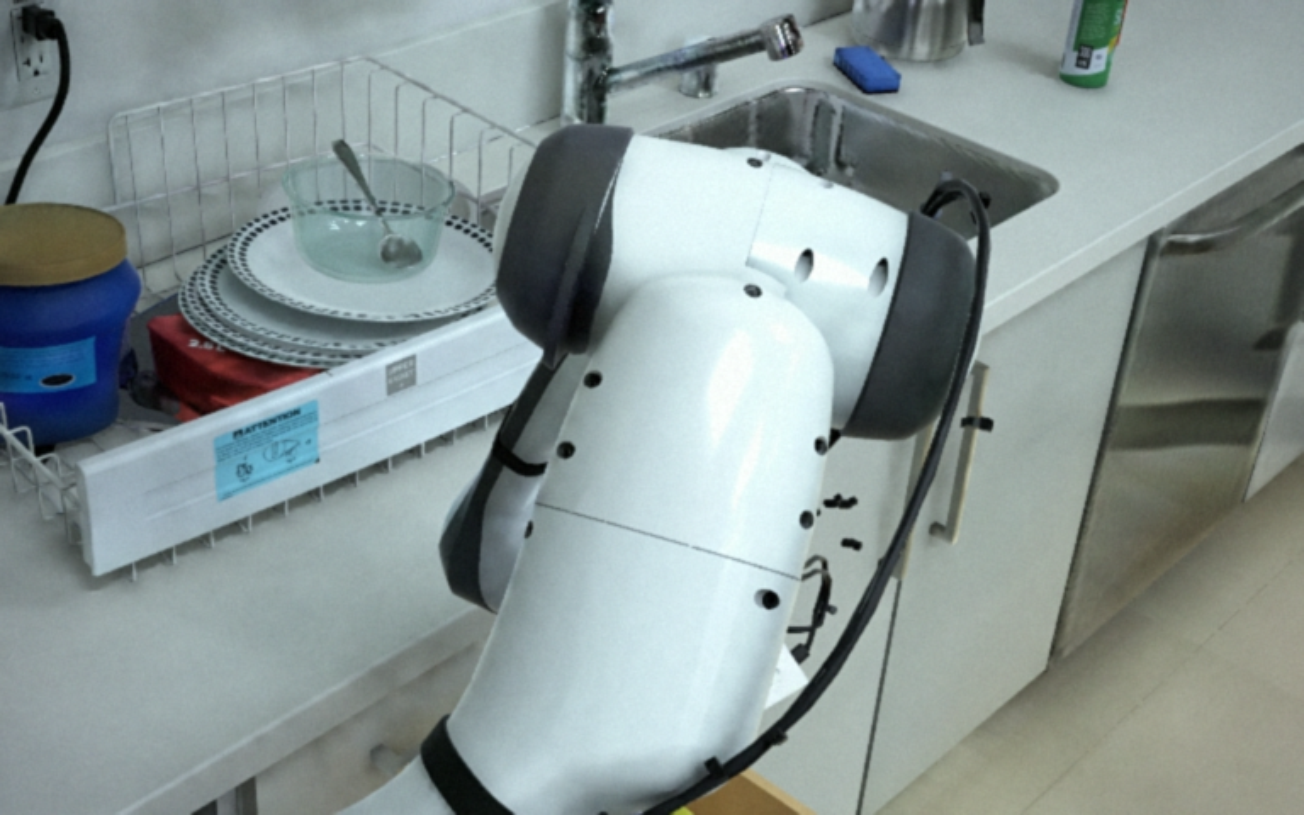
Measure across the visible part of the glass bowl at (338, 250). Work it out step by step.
Physical span ≈ 14.0 cm
Opposite edges: (290, 218), (446, 218)
Span in the image = 446 − 290 = 156 px
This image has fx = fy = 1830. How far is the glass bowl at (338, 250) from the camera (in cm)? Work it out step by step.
Distance from the camera = focal length × physical span ÷ span in the image = 1830 × 14.0 ÷ 156 = 164.2 cm
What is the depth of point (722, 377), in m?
0.681
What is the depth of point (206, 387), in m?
1.567
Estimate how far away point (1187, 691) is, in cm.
274.3
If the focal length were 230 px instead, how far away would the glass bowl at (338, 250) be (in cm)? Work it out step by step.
Distance from the camera = focal length × physical span ÷ span in the image = 230 × 14.0 ÷ 156 = 20.6 cm
